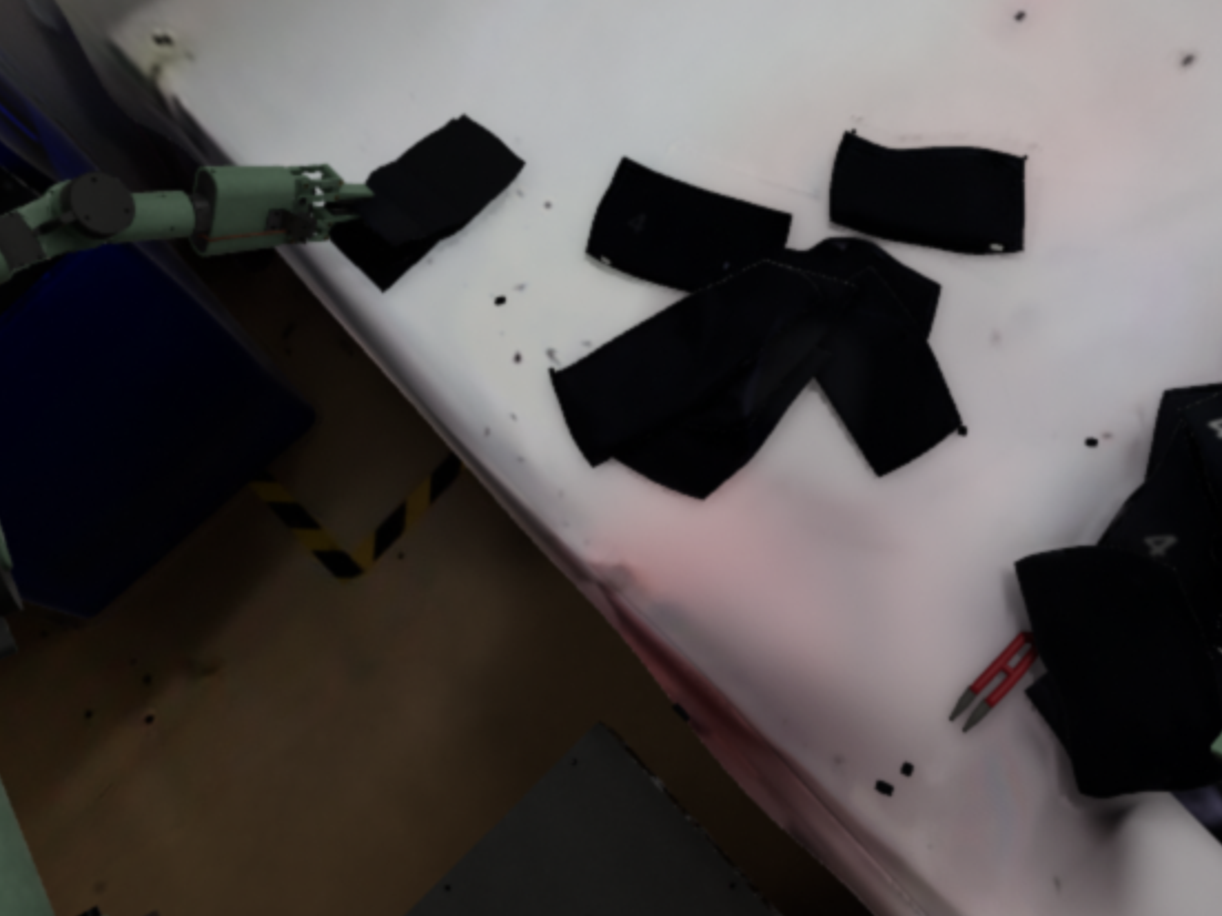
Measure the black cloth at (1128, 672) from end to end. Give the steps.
Physical size ≈ 21.9 cm
Opposite edges: (1094, 546), (1161, 791)
Size in the image = √((1161 − 1094)² + (791 − 546)²) = 254 px
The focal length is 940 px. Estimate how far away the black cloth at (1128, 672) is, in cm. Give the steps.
Depth = focal length × physical size ÷ size in the image = 940 × 21.9 ÷ 254 = 81.0 cm
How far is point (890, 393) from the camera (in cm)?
101.9
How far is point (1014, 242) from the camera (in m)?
1.067
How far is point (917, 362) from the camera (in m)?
1.025
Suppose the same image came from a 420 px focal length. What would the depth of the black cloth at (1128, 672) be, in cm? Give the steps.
Depth = focal length × physical size ÷ size in the image = 420 × 21.9 ÷ 254 = 36.2 cm
